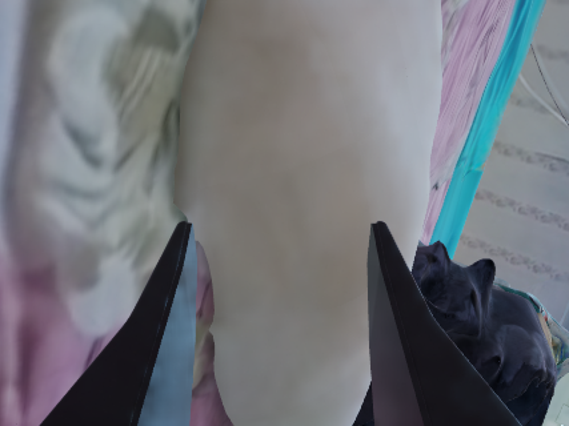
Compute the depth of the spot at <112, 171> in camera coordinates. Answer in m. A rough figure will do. 0.19
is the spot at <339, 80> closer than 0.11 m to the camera nope
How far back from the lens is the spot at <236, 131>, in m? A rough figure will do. 0.20
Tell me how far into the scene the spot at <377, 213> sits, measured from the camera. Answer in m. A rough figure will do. 0.26
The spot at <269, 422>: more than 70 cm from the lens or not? nope
